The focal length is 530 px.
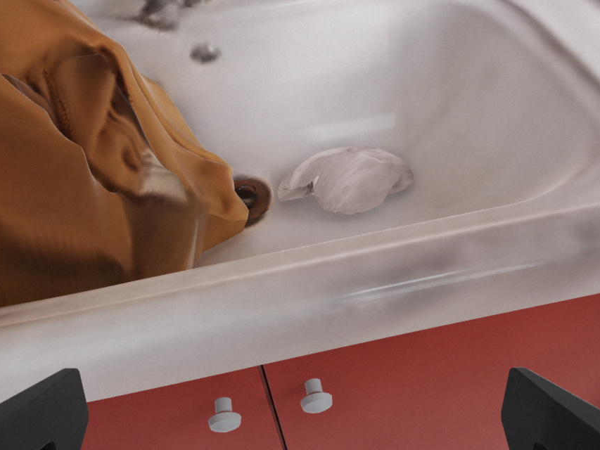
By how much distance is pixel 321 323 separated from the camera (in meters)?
0.275

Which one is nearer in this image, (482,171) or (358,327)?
(358,327)

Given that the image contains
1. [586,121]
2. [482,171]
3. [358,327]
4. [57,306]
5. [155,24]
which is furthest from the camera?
[155,24]

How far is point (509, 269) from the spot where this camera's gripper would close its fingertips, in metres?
0.196

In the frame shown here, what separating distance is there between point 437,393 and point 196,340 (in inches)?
10.67

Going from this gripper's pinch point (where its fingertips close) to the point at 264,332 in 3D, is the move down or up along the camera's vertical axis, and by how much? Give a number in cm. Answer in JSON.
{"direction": "down", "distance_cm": 2.0}

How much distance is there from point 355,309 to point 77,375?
0.180 meters

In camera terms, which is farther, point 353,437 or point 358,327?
point 353,437

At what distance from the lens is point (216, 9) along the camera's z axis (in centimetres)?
52.9

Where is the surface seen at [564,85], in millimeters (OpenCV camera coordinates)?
(212, -112, 426)

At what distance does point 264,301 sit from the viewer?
0.883 feet

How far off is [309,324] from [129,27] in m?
0.393

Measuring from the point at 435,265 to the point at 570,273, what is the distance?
0.076 m

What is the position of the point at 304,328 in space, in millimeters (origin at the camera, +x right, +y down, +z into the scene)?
(2, 54, 275)

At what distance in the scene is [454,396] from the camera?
1.541 feet

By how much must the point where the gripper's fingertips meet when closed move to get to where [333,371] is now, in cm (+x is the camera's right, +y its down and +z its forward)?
(2.6, 7.3, 27.5)

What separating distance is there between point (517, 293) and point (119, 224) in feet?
0.865

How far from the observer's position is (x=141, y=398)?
0.364 m

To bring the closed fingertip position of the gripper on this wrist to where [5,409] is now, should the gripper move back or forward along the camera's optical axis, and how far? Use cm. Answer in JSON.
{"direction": "back", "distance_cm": 2.5}

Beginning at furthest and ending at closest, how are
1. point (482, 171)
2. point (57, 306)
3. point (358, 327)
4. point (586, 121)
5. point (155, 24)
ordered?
point (155, 24), point (482, 171), point (586, 121), point (57, 306), point (358, 327)

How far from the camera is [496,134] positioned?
48.7 cm

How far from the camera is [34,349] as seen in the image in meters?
0.261

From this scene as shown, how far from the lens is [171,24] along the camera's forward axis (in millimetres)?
525

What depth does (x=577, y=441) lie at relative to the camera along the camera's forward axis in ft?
0.275

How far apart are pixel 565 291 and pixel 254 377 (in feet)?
0.684

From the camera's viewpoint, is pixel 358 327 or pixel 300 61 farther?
pixel 300 61

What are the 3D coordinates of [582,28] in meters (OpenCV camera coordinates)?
(0.238, -0.166, 0.449)
